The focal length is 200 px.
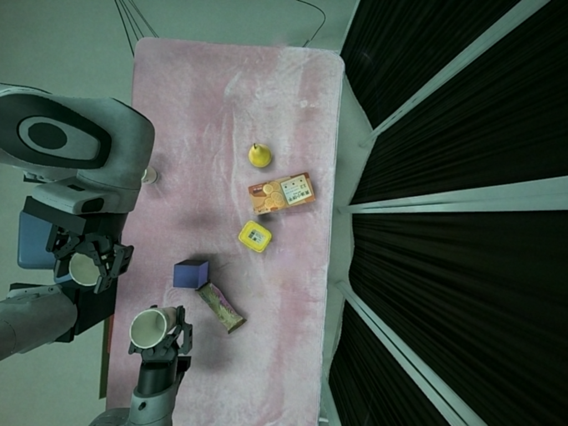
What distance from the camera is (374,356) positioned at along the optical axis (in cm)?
80.2

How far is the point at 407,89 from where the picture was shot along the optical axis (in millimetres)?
864

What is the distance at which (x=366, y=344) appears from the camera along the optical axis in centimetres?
86.7

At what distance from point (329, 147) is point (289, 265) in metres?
0.428

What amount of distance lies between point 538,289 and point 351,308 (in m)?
0.839

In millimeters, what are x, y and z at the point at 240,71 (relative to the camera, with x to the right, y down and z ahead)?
(-149, -484, 688)

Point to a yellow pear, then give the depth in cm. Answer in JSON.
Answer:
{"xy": [259, 159], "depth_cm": 62.7}

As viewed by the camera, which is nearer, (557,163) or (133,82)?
(557,163)

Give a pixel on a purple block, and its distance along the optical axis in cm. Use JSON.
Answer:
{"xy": [194, 279], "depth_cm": 60.2}

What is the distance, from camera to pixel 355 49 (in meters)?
1.024

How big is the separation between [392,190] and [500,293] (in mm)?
425

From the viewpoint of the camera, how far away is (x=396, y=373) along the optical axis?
66.6cm

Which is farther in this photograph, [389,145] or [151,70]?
[389,145]

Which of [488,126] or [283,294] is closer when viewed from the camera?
[488,126]

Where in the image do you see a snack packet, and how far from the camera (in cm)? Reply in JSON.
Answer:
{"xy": [210, 294], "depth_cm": 62.9}

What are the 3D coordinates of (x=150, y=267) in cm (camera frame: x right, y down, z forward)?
(-44.4, 18.2, 66.8)

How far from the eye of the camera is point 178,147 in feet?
2.222

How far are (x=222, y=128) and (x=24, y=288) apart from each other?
0.815 meters

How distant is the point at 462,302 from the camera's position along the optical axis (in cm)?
47.6

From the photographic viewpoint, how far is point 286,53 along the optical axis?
69.5 cm
